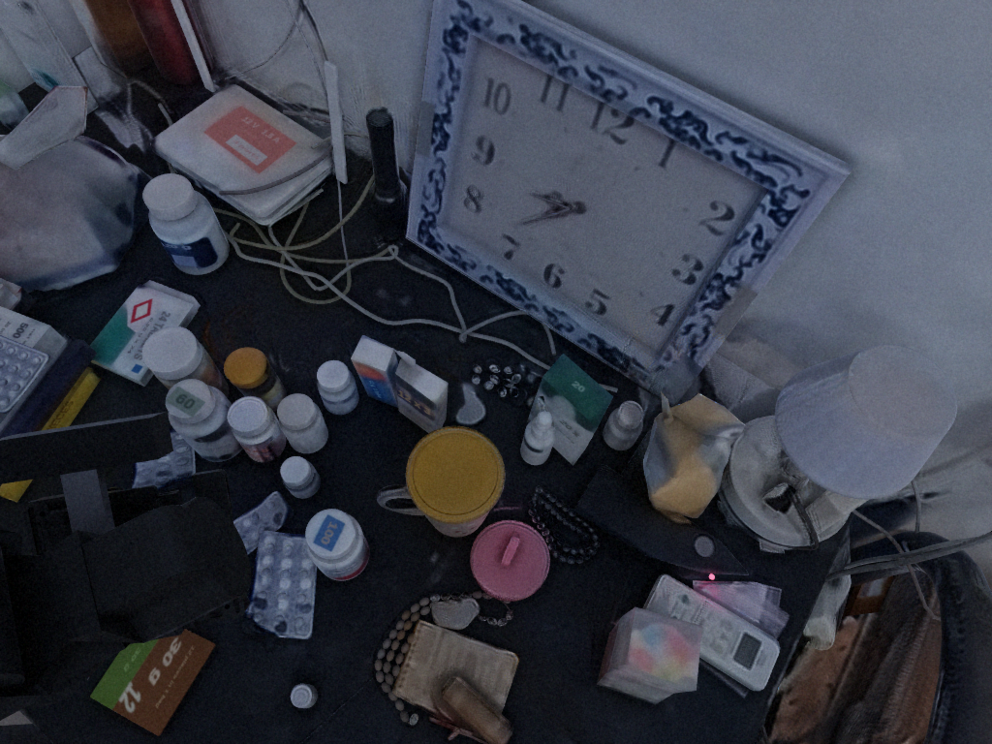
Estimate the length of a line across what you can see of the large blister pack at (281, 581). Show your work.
Actual size ≈ 9.3 cm
Edge pixels: (276, 636), (287, 532)
Size in the image = √((287 − 276)² + (636 − 532)²) = 105 px
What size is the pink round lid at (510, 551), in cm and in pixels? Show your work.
Actual size ≈ 7.5 cm
Edge pixels: (510, 520), (510, 601)
Size in the image = 601 − 520 = 81 px
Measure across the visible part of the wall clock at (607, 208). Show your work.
Actual size ≈ 37.9 cm
Edge pixels: (419, 114), (764, 286)
Size in the image = √((764 − 419)² + (286 − 114)²) = 385 px
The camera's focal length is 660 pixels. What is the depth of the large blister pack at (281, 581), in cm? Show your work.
Distance from the camera = focal length × actual size ÷ size in the image = 660 × 9.3 ÷ 105 = 58.5 cm
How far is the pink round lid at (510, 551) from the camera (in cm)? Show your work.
Distance from the camera = focal length × actual size ÷ size in the image = 660 × 7.5 ÷ 81 = 61.1 cm
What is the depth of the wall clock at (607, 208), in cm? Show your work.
Distance from the camera = focal length × actual size ÷ size in the image = 660 × 37.9 ÷ 385 = 65.0 cm
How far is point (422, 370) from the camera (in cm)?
63.6
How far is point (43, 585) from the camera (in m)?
0.308
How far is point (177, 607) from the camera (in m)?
0.325
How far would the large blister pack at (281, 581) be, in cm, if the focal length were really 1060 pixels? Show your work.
Distance from the camera = focal length × actual size ÷ size in the image = 1060 × 9.3 ÷ 105 = 93.9 cm
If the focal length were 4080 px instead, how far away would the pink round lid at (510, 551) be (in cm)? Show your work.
Distance from the camera = focal length × actual size ÷ size in the image = 4080 × 7.5 ÷ 81 = 377.8 cm
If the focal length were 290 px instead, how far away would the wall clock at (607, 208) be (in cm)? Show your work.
Distance from the camera = focal length × actual size ÷ size in the image = 290 × 37.9 ÷ 385 = 28.5 cm
